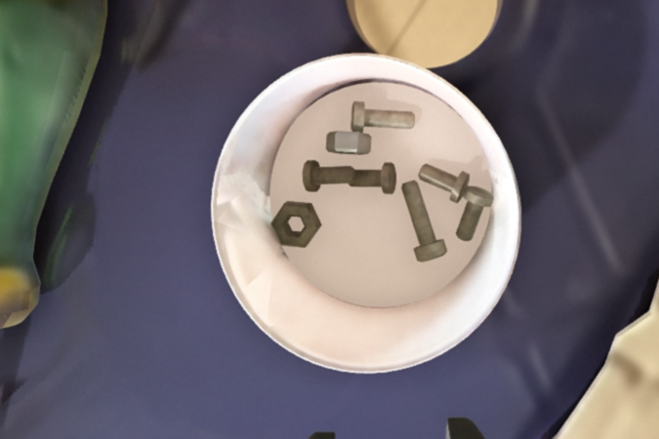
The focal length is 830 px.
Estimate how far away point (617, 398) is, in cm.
19.9
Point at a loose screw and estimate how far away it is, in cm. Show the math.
Location: (469, 222)
Edges: (463, 240), (481, 188)
Span in pixels = √((481 - 463)² + (240 - 188)²) = 55 px
True span ≈ 1.4 cm
Distance = focal length · true span / span in pixels = 830 · 1.4 / 55 = 21.1 cm
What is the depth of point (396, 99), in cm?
20.9
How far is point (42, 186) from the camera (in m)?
0.208
